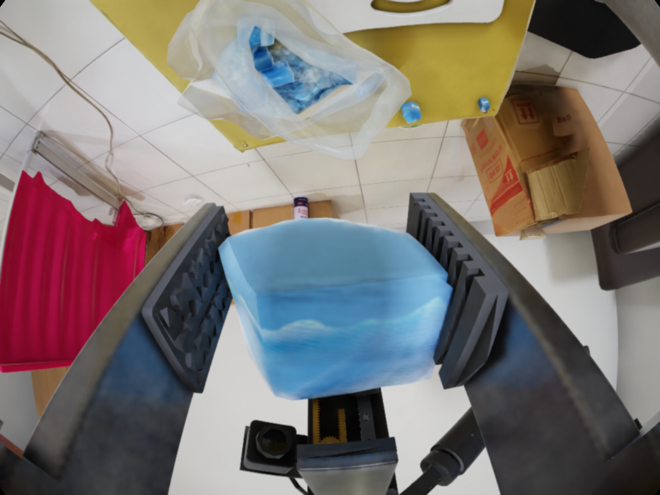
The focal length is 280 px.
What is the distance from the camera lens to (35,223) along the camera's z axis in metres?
0.503

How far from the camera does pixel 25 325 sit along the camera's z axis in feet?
1.426

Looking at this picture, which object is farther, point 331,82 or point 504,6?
point 331,82

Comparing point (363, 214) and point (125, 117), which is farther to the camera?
point (363, 214)

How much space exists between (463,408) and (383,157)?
1.577 metres

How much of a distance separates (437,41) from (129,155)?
3.175ft

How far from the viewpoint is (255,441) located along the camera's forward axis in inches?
4.33

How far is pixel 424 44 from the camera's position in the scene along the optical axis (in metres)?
0.249

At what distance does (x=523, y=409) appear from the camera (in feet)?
0.086

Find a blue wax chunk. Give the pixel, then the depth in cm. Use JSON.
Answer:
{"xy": [296, 288], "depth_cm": 4.3}

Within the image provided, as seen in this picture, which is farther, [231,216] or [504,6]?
[231,216]

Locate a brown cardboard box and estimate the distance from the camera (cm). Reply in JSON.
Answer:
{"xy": [541, 127], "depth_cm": 45.8}

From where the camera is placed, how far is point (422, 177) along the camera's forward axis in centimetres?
109.6

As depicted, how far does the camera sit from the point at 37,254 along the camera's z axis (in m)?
0.514

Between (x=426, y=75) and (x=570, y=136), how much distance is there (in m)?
0.441

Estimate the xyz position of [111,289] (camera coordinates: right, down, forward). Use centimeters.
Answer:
(-86.9, 16.8, 87.4)

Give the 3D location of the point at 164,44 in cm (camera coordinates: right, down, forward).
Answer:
(-18.3, -22.4, 21.4)

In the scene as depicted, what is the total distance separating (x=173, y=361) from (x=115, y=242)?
1227 mm

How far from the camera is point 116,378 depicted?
0.025 metres
